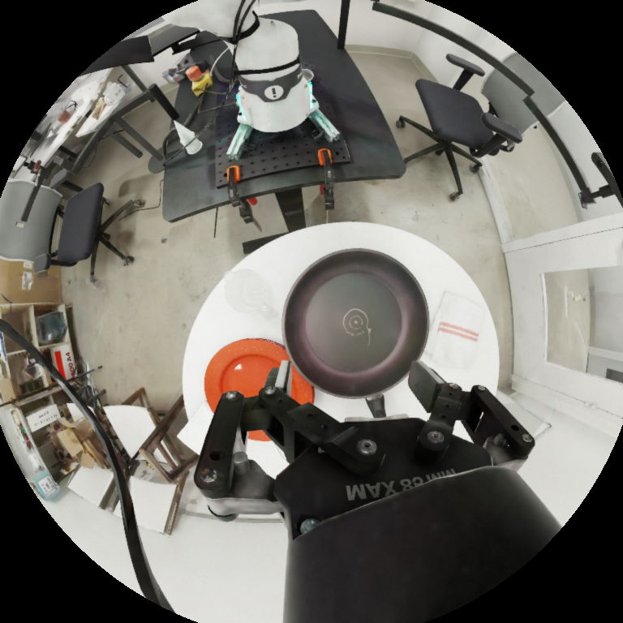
the dark pan at (356, 293) forward separation from the fingertips along the approach axis: 34 centimeters
three-part TCP move to the clear measuring cup at (251, 293): left: 16 centimeters, up: 0 centimeters, forward: 35 centimeters
forward distance from the jaw tips along the approach axis to point (251, 255): 36 centimeters
wrist cam up-down from the gripper axis to point (251, 255): up: 9 centimeters
gripper lateral delta to point (251, 255): left: 16 centimeters
